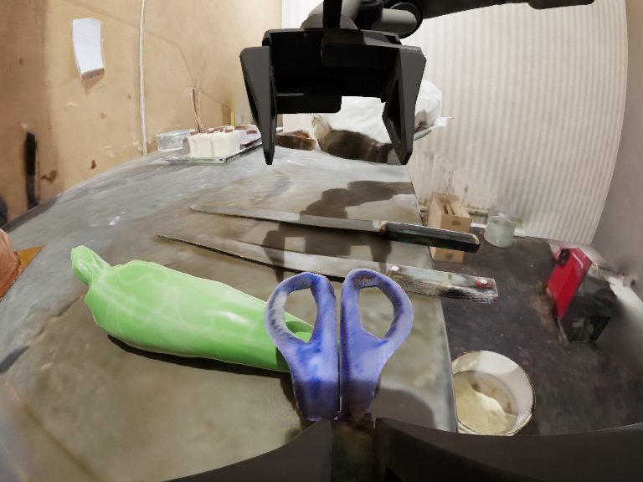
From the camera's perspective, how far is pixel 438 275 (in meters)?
0.225

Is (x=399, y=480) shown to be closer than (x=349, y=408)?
Yes

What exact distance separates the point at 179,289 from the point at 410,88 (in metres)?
0.184

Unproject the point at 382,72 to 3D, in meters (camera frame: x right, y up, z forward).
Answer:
(0.049, 0.137, 0.202)

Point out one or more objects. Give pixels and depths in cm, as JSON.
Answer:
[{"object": "long metal utensil", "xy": [444, 281], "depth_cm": 21.8}, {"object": "green icing bag", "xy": [146, 297], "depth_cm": 14.2}, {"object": "scissors", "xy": [316, 366], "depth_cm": 8.1}, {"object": "palette knife", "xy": [408, 237], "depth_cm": 29.7}]

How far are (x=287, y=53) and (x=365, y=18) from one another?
103mm

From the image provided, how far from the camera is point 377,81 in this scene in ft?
0.694

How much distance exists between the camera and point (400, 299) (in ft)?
0.361

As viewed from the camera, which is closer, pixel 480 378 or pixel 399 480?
pixel 399 480

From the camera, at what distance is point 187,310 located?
139mm

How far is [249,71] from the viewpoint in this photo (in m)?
0.153

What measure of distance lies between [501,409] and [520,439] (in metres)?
0.925

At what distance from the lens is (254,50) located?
0.154 meters

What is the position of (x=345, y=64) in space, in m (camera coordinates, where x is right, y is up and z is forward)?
(0.017, 0.124, 0.174)

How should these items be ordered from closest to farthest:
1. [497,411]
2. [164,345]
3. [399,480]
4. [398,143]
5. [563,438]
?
[563,438], [399,480], [164,345], [398,143], [497,411]

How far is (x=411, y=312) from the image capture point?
105 millimetres

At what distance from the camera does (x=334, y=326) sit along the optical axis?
3.94 inches

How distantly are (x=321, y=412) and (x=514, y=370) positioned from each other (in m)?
0.918
